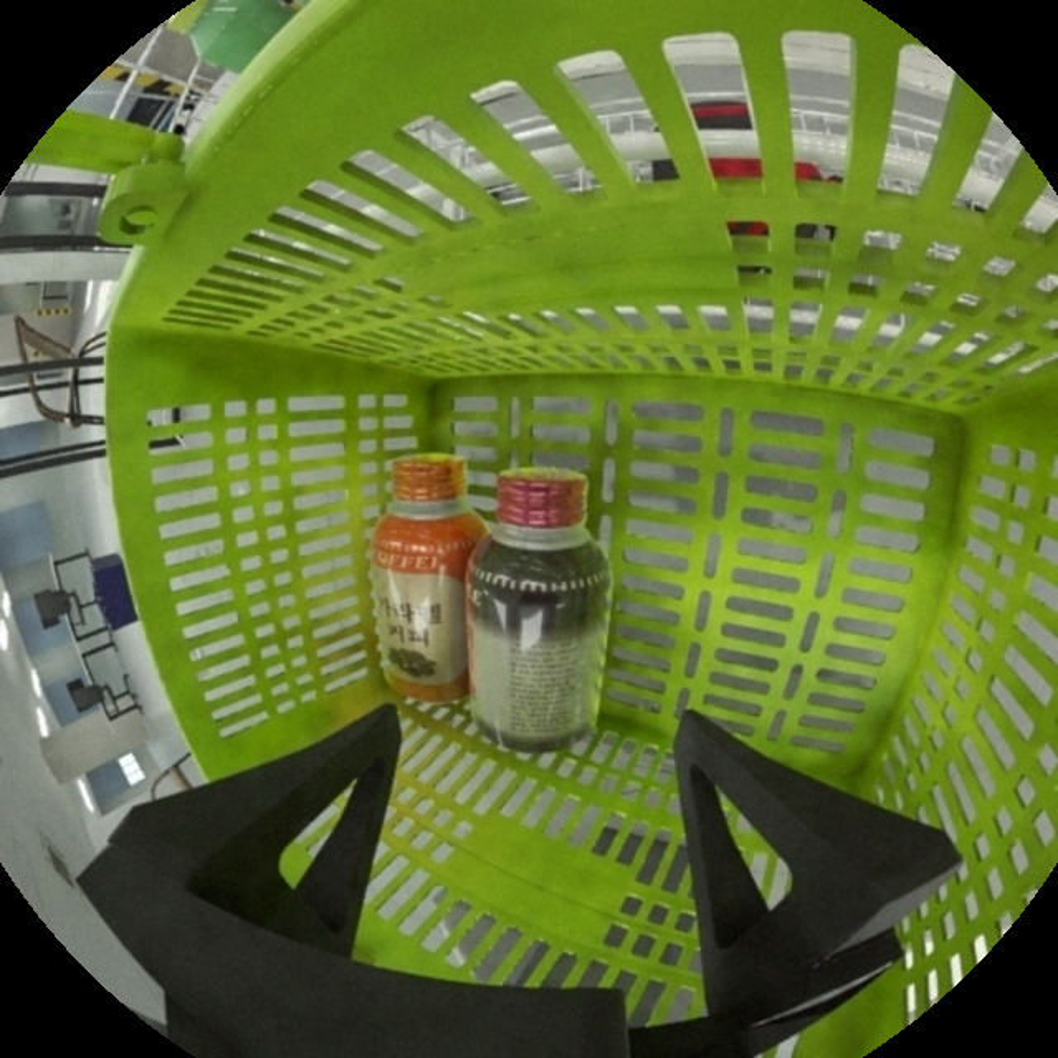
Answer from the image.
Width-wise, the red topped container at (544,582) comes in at 6.0 centimetres.
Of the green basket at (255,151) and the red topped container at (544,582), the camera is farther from the red topped container.
